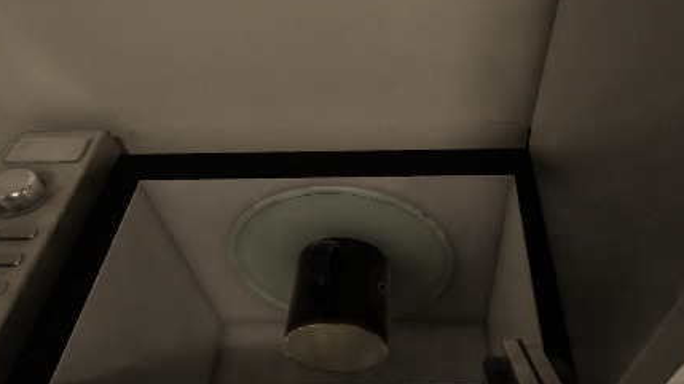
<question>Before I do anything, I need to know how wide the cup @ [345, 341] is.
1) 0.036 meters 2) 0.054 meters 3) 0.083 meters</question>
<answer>3</answer>
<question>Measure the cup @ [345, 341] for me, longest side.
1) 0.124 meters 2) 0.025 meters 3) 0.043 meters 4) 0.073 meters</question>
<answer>1</answer>
